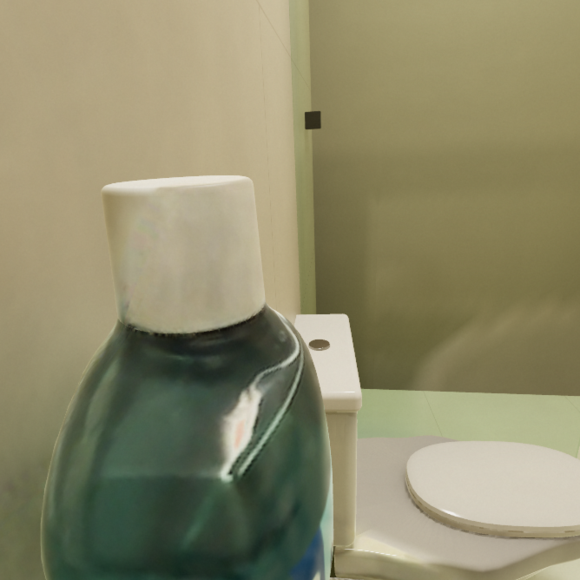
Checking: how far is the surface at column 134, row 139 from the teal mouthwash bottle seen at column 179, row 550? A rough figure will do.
They're about 19cm apart.
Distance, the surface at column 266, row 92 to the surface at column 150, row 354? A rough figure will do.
They're about 59cm apart.
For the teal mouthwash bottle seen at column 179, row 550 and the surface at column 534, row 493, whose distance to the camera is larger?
The surface at column 534, row 493 is deeper.
